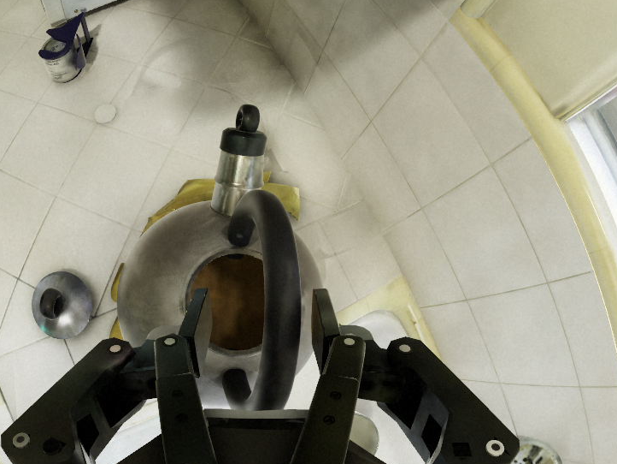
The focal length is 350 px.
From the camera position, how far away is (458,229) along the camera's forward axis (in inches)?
12.85

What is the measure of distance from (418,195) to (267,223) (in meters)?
0.24

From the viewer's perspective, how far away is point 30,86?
0.36m

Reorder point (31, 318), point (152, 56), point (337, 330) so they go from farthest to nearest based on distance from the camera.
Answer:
point (152, 56) > point (31, 318) > point (337, 330)

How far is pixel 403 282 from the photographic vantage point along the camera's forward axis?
1.440 feet

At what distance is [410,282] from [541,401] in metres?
0.22

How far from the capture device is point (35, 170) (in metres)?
0.34

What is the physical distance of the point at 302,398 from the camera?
532 millimetres

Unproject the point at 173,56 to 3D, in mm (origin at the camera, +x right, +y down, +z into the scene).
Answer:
(-188, -251, 435)

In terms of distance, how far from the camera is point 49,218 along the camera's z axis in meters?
0.33

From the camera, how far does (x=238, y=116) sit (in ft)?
0.85

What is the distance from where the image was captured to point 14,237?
12.37 inches

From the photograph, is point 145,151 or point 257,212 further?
point 145,151

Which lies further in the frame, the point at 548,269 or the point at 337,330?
the point at 548,269

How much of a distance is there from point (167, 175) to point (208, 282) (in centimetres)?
13.7

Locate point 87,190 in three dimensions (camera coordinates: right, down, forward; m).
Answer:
(-0.257, -0.048, 0.356)

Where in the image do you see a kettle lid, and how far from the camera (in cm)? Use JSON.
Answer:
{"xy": [64, 301], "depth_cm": 29.9}

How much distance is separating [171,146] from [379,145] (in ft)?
0.81
